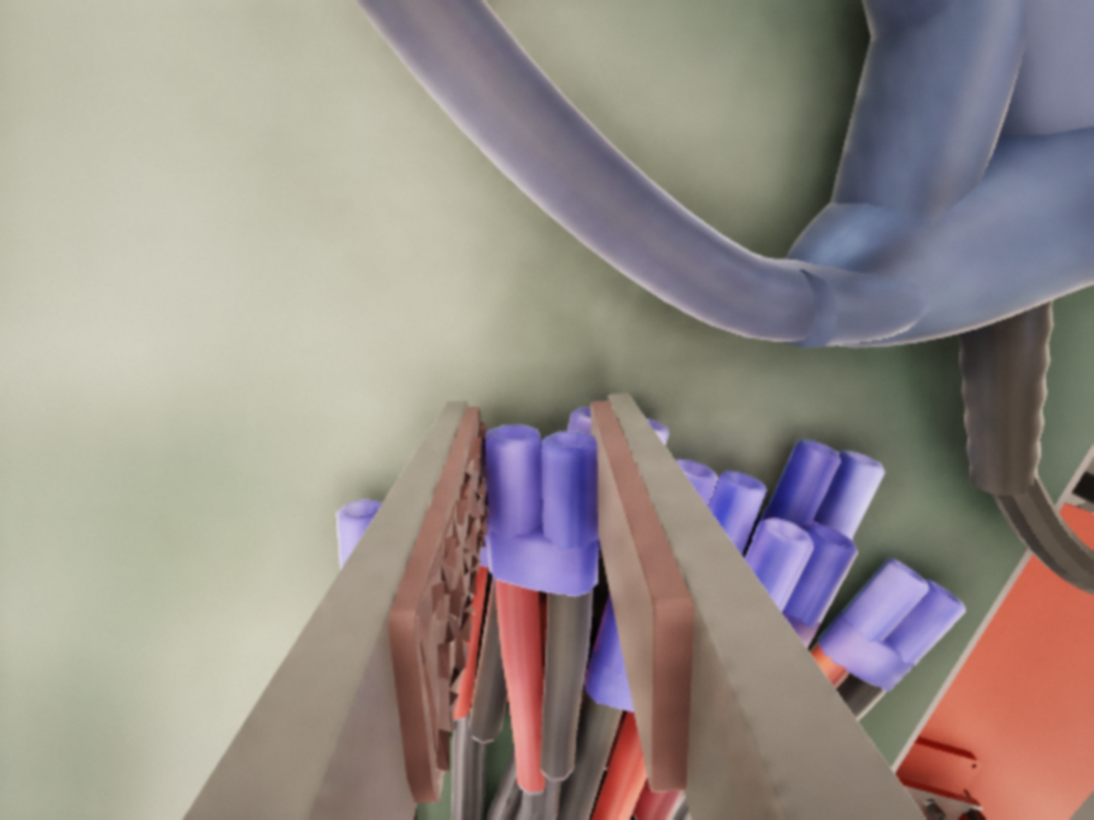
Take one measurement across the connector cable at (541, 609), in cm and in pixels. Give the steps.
True span ≈ 1.6 cm
Endpoints: (497, 609), (591, 609)
Span in the image = 591 - 497 = 94 px
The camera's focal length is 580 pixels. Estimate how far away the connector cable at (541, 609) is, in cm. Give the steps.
Depth = focal length × true span / span in the image = 580 × 1.6 / 94 = 9.9 cm
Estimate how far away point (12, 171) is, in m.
0.091
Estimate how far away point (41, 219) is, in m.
0.093
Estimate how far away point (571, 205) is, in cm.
6.5
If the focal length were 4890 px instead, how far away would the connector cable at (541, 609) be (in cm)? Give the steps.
Depth = focal length × true span / span in the image = 4890 × 1.6 / 94 = 83.2 cm
